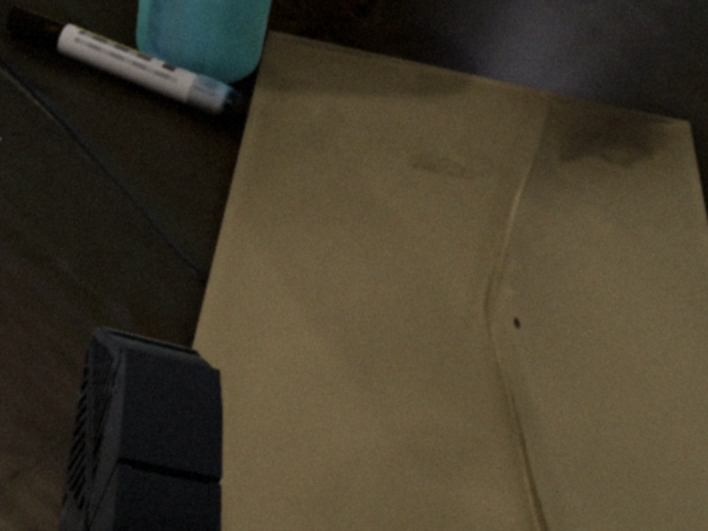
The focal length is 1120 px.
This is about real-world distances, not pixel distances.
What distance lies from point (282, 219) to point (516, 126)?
16.7 centimetres

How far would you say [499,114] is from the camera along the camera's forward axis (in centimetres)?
64.0

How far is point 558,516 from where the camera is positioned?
451 mm

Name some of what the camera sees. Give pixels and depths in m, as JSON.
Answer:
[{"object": "marker", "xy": [110, 59], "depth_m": 0.581}]

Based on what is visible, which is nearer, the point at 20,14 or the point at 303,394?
the point at 303,394

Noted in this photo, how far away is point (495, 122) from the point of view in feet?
2.081

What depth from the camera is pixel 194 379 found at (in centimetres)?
27.1

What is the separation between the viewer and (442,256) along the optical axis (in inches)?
21.61

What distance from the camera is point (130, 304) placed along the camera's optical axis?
487mm

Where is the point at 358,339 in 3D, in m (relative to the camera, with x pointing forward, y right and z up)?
(0.498, 0.002, -0.033)

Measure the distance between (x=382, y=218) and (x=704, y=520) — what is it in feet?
0.670

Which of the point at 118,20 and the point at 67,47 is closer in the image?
the point at 67,47

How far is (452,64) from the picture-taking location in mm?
670

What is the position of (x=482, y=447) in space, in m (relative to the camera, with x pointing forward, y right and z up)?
(0.473, 0.054, -0.077)

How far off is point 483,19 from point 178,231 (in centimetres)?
28.4

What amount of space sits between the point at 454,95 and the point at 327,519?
11.73 inches

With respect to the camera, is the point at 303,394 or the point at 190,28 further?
the point at 190,28

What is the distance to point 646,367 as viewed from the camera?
526mm
